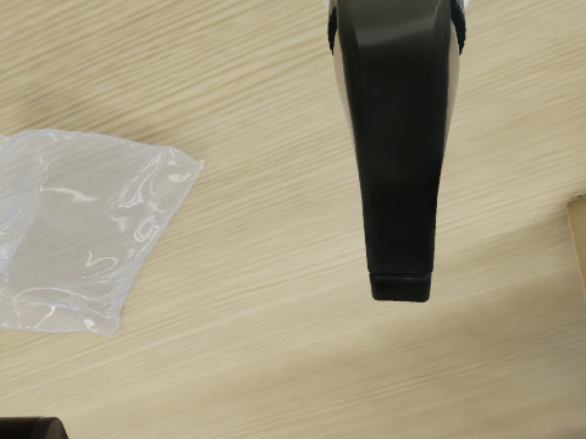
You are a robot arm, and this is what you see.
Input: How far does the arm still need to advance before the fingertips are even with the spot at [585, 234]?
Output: Roughly 0.274 m.
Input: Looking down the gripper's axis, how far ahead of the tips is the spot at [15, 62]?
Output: Roughly 0.309 m.
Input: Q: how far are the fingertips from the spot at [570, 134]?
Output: Roughly 0.371 m.
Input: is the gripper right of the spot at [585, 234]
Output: No.
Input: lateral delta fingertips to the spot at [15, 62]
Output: Left 0.193 m.
